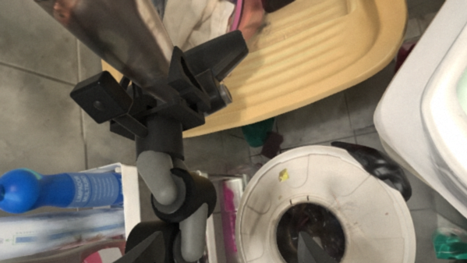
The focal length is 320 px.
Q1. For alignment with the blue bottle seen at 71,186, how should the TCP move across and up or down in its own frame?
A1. Left 27.6 centimeters, then down 16.6 centimeters.

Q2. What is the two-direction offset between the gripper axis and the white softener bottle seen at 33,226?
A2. Left 29.0 centimeters, then down 17.8 centimeters.

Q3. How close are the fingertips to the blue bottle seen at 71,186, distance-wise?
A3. ~44.6 centimeters.

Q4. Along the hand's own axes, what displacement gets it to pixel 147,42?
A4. Left 10.7 centimeters, then up 6.0 centimeters, then forward 26.1 centimeters.

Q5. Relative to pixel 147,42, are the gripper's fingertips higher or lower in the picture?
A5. Lower.

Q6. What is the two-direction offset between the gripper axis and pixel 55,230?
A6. Left 27.2 centimeters, then down 19.6 centimeters.

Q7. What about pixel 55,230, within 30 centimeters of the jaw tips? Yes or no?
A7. No.

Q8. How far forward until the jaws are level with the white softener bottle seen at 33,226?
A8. ~22.5 centimeters.

